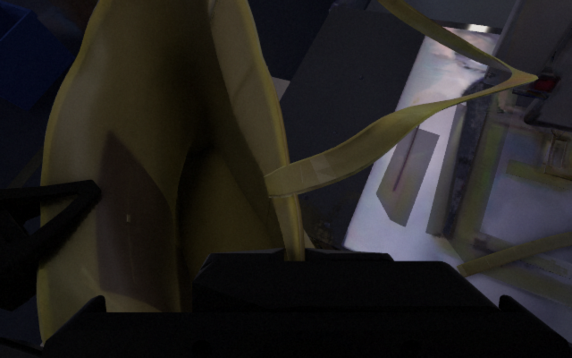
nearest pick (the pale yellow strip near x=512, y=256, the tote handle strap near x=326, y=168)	tote handle strap
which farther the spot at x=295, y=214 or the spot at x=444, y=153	spot at x=444, y=153
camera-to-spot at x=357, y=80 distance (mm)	574
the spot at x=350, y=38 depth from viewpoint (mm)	619
